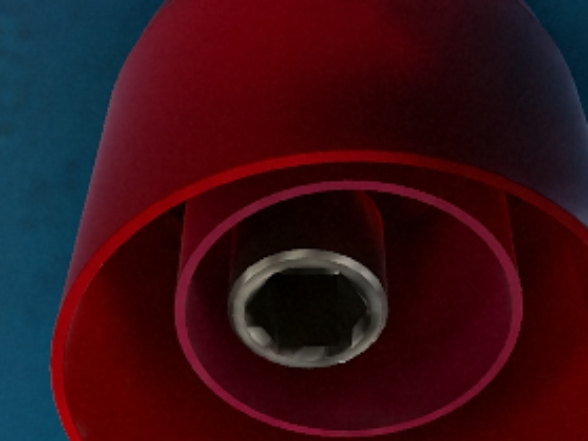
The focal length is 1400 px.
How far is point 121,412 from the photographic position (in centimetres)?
14.5

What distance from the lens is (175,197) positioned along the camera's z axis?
116 mm

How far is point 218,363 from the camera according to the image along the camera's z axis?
0.146 metres

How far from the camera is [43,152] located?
16.9 cm

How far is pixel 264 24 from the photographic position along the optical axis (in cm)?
13.2

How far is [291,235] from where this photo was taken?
0.461 ft

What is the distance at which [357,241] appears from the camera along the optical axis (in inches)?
5.60
